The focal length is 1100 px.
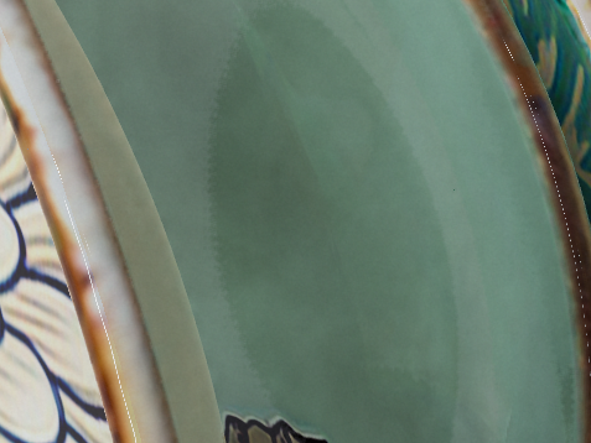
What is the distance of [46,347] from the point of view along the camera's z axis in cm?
12.5

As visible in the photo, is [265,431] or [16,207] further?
[265,431]

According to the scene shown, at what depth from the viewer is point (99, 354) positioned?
0.064 meters

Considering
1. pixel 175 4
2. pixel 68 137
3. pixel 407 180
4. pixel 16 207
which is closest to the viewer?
pixel 68 137

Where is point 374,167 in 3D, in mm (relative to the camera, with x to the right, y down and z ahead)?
(12, -8, 171)

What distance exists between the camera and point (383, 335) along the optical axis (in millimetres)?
176

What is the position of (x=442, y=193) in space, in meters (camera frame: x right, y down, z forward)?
(0.022, -0.004, 0.161)

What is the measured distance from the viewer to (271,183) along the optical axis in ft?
0.616

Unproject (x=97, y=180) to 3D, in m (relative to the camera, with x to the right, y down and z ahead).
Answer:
(-0.012, -0.003, 0.067)

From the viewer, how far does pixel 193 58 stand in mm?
196

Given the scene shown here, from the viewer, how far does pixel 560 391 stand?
139 mm

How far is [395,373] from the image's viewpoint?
6.93 inches

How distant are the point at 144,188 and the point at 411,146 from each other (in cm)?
8.2

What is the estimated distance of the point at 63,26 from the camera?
8.5 cm

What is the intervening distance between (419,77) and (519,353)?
4.1 centimetres

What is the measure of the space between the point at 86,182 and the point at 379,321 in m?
0.116

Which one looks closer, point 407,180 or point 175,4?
point 407,180

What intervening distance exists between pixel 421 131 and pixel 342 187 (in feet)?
0.068

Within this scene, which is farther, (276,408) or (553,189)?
(276,408)

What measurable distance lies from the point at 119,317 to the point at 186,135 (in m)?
0.138

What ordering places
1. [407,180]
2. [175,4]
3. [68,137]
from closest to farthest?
[68,137], [407,180], [175,4]

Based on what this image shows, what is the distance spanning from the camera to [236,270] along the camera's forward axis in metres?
0.198

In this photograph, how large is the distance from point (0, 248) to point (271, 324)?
7.3cm
